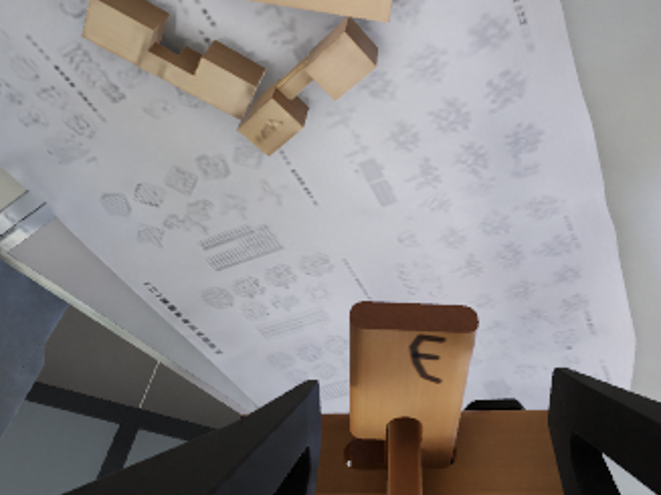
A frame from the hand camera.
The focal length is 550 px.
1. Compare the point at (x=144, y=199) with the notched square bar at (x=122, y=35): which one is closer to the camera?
notched square bar at (x=122, y=35)
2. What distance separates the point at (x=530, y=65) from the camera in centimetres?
24.3
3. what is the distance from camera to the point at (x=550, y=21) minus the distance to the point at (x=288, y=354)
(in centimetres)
-17.6
